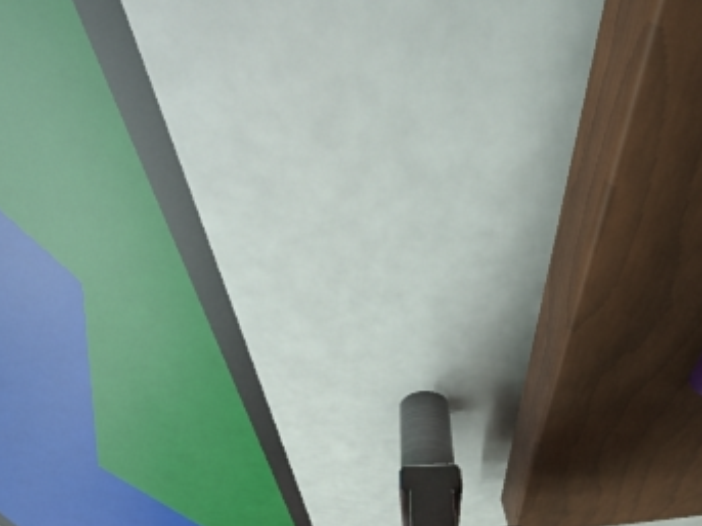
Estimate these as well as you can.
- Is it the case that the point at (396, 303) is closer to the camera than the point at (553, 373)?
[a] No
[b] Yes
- [a] No
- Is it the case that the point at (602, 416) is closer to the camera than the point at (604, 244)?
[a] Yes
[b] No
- [b] No
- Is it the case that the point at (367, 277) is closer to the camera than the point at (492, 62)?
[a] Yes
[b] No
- [b] No
